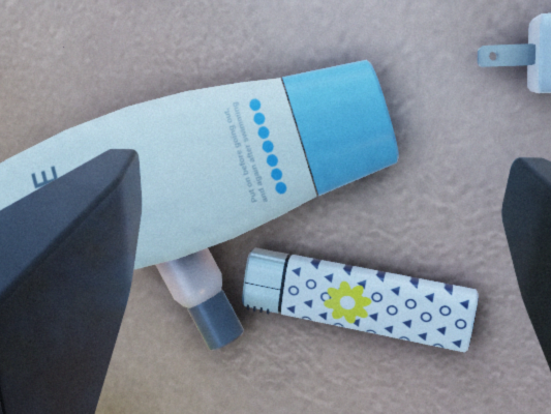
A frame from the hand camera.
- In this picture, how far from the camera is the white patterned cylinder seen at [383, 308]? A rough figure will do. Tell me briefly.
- Around 27cm.
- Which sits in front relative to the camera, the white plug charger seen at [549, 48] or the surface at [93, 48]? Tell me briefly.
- It looks like the white plug charger seen at [549, 48] is nearer.
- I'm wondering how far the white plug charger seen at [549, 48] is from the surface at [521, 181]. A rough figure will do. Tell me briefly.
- I'd say 13cm.
